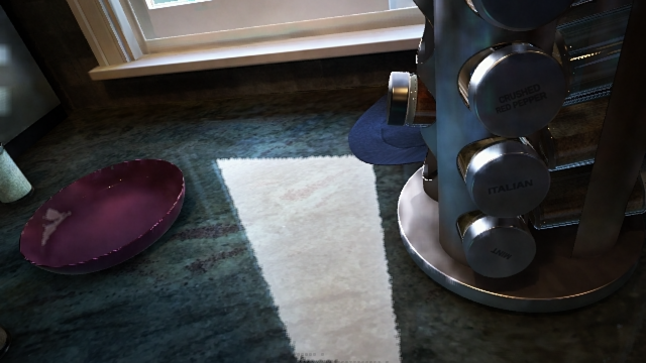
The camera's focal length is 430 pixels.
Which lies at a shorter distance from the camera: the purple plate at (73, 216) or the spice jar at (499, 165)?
the spice jar
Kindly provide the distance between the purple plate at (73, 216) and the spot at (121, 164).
around 85 millimeters
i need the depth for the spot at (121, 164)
around 561 millimeters
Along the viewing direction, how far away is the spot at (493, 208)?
around 253 millimeters
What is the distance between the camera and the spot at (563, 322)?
around 309 millimeters
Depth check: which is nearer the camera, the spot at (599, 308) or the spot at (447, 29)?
the spot at (447, 29)
